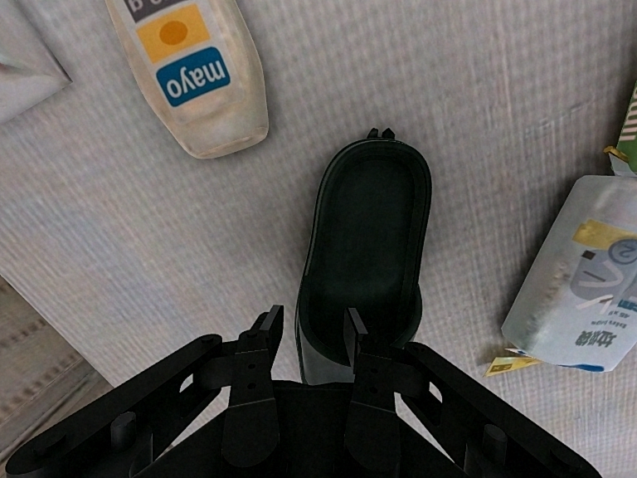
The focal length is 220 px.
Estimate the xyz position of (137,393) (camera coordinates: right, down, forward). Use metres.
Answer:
(-0.055, 0.047, 0.066)

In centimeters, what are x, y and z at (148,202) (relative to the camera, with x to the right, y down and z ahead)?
(-14.8, -3.1, 18.8)

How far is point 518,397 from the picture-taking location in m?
0.279

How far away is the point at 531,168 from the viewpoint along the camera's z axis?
0.610 ft

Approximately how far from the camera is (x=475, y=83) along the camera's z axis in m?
0.165

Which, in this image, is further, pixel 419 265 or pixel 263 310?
pixel 263 310

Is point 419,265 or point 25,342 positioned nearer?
point 419,265

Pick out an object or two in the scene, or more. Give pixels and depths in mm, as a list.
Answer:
- mayonnaise bottle [183, 87]: 125 mm

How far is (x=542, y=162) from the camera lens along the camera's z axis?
0.185 meters

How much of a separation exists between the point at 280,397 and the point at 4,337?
0.452 m

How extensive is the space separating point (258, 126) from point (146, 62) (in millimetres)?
67

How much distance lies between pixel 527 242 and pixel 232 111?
0.278m

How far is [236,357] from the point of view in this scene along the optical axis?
0.078m

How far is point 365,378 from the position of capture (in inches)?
2.76

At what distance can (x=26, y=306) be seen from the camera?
0.307 metres

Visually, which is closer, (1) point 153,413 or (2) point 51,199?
(1) point 153,413

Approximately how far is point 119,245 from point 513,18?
0.364m

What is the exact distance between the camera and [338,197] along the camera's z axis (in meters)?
0.175
